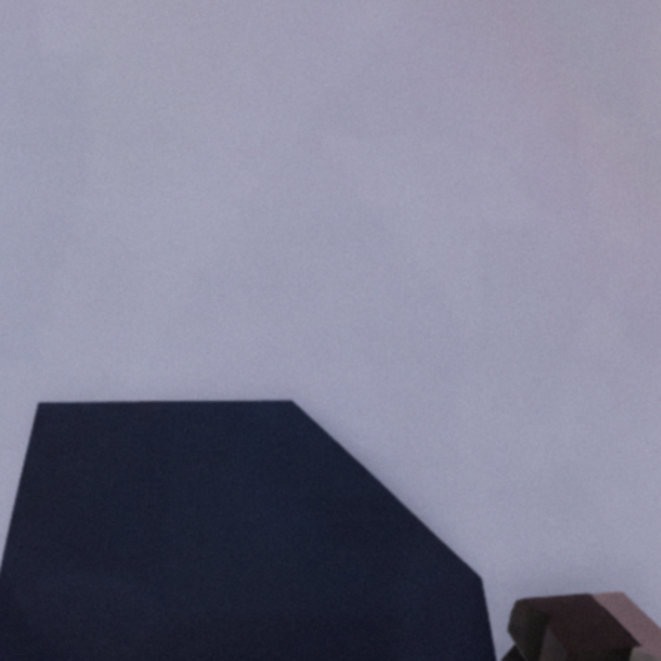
<question>What's the distance to pixel x=153, y=547 from the camera position?</question>
<answer>10.7 centimeters</answer>
<question>Judge whether pixel x=140, y=431 lies more than 6 centimeters away from the camera.</question>
<answer>Yes</answer>
<question>Pixel x=110, y=525 from pixel x=140, y=431, distance?</question>
<answer>1.5 centimeters</answer>
<question>distance from camera to pixel x=455, y=572?</question>
<answer>11.2 centimeters</answer>
